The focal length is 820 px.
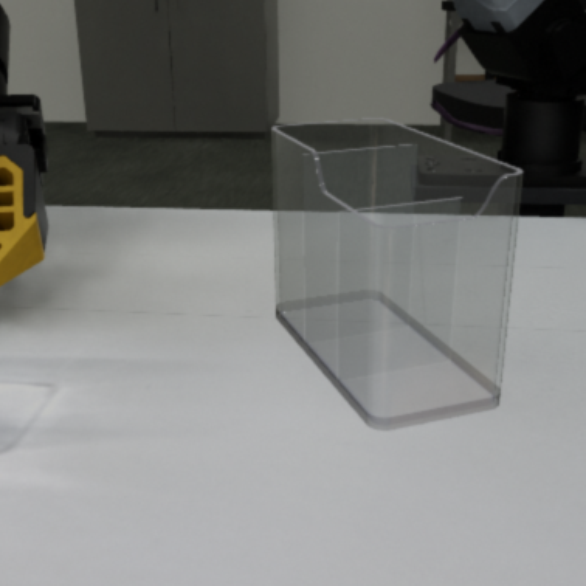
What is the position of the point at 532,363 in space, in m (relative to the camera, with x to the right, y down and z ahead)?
(0.111, 0.033, 0.385)

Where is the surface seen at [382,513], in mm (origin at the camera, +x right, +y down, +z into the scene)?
(30, 75, 282)

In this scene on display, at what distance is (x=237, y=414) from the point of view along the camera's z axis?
343 mm

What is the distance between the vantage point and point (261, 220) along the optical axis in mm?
597

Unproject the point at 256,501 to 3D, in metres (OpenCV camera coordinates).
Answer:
(-0.013, 0.073, 0.288)

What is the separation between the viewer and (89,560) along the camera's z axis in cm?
26.0

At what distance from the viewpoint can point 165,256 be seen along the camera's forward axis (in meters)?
0.53

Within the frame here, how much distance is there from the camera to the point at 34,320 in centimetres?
43.5

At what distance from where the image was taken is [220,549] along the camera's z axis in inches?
10.43

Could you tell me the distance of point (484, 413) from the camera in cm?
34.3

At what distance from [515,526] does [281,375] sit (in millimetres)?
133

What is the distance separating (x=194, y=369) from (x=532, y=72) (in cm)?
38.9

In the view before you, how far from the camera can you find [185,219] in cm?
60.2

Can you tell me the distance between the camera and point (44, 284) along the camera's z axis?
19.02 inches
